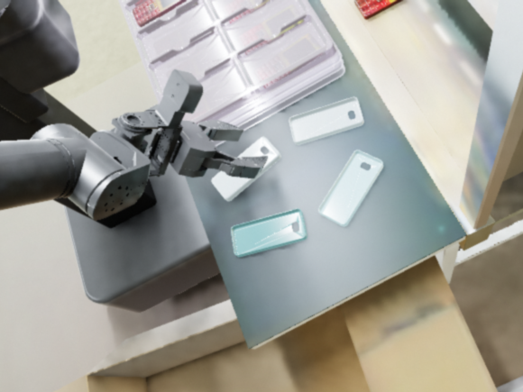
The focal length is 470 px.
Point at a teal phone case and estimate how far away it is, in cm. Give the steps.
Pixel: (275, 237)
Endpoints: (232, 242), (304, 223)
Apparent span = √((304 - 232)² + (242 - 223)²) = 74 px
Physical span ≈ 13.9 cm
Depth = focal length × physical span / apparent span = 470 × 13.9 / 74 = 88.3 cm
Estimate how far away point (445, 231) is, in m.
0.79
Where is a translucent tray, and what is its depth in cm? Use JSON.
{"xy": [313, 72], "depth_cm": 90.0}
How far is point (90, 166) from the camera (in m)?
0.59
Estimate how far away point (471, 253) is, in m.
1.28
